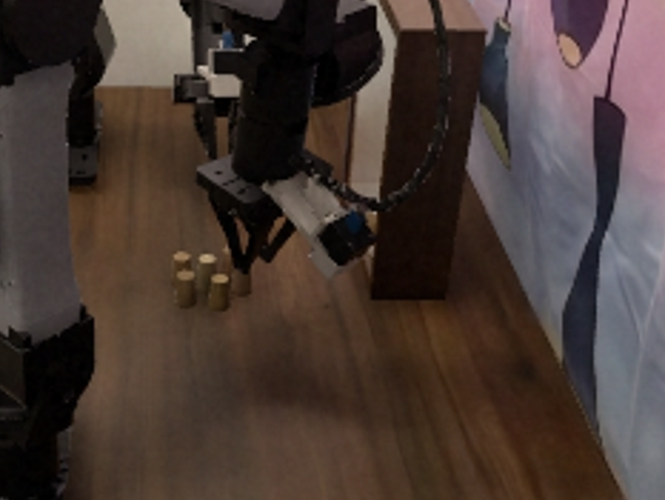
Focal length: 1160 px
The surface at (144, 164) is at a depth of 1323 mm.
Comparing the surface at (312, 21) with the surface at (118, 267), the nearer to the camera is the surface at (312, 21).
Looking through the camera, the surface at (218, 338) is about 1045 mm away.
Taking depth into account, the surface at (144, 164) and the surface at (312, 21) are 523 mm apart.
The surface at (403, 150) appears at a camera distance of 1038 mm.
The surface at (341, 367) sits 1024 mm from the camera.
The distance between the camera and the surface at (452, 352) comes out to 1056 mm.
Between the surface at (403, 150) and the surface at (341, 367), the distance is 200 mm.
